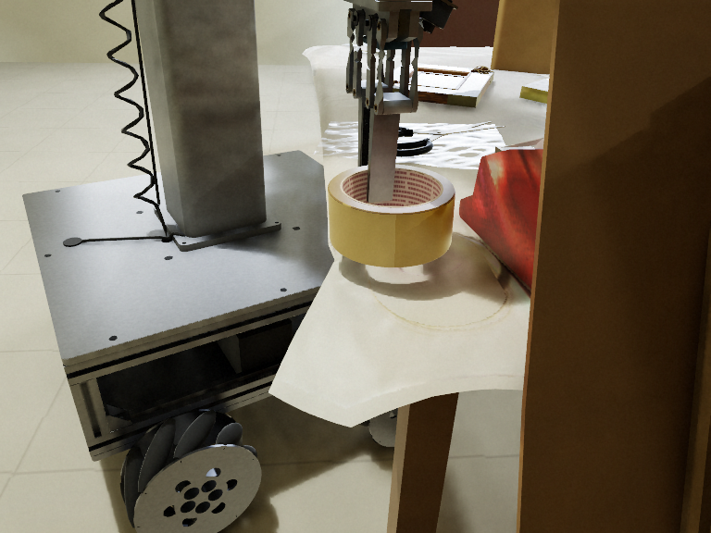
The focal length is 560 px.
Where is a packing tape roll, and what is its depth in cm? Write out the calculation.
Position in the image: (401, 233)
Endpoints: (328, 216), (453, 216)
Size in the image = 453 - 328 = 125 px
Physical size ≈ 9.4 cm
Distance from the camera = focal length × physical size / size in the image = 560 × 9.4 / 125 = 42.1 cm
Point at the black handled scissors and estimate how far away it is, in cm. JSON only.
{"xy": [405, 132], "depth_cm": 73.0}
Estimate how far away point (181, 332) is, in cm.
72.5
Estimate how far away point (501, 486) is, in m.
0.894
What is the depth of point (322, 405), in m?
0.352
